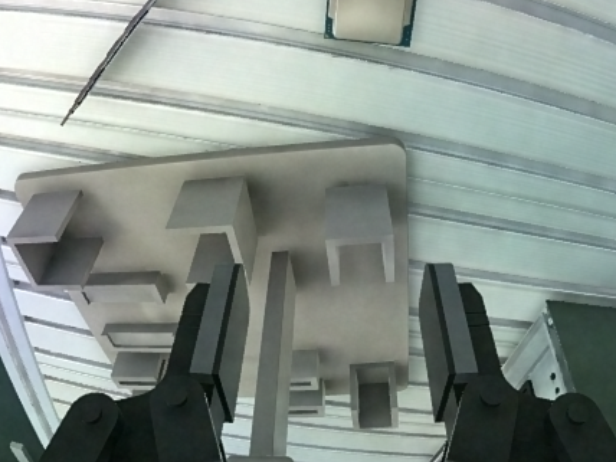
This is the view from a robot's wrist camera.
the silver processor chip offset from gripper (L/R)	right by 1.9 centimetres
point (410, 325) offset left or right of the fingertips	right by 4.9 centimetres
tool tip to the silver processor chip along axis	11.9 centimetres
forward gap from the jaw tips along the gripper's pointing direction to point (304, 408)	9.3 centimetres
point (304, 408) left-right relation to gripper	left
